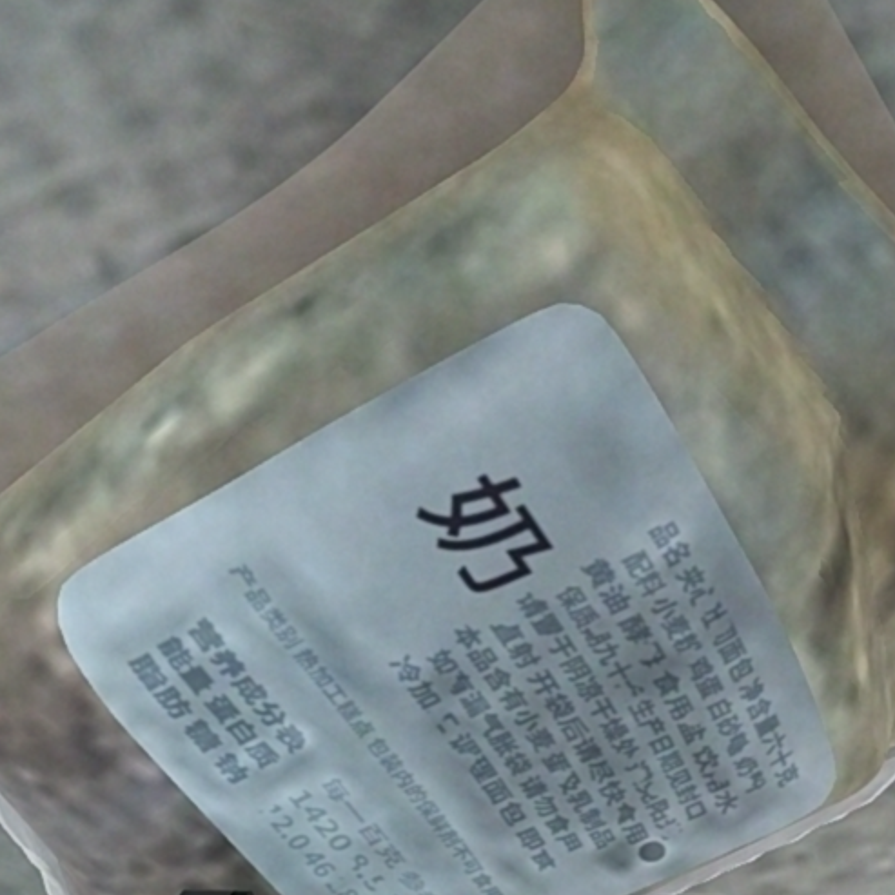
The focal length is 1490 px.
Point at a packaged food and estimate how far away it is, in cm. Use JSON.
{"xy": [465, 658], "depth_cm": 15.9}
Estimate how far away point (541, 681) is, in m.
0.161
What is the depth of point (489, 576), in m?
0.153
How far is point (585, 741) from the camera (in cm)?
16.7
